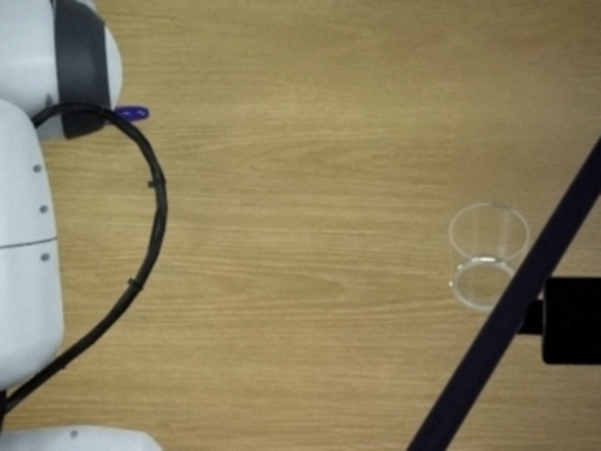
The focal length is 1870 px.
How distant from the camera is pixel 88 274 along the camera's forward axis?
2.017 meters

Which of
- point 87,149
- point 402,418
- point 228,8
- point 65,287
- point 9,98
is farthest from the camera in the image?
point 228,8

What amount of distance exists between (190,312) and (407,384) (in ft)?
0.814

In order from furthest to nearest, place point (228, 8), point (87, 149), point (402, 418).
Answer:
1. point (228, 8)
2. point (87, 149)
3. point (402, 418)

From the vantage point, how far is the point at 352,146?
213.3cm

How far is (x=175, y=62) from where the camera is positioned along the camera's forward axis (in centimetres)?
224.4

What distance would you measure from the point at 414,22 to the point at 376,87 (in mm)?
124

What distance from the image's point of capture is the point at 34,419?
1.885m

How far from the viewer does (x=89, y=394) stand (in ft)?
6.248

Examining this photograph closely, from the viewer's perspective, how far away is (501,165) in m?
2.102

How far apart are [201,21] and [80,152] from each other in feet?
0.845

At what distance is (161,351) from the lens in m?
1.938

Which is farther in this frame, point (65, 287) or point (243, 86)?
point (243, 86)

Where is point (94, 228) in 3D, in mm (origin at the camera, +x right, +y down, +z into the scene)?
(-228, 3, 2063)

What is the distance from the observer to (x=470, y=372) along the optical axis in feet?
4.477

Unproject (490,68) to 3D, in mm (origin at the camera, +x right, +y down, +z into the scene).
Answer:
(225, -186, 2212)

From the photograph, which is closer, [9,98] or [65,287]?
[9,98]

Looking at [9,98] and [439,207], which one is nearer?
[9,98]

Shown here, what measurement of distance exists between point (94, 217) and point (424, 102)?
410mm

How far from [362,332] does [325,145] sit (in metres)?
0.283

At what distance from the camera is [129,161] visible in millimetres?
2132

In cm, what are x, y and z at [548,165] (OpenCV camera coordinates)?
(27.9, -6.8, 209.9)

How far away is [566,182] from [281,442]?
1.538 ft
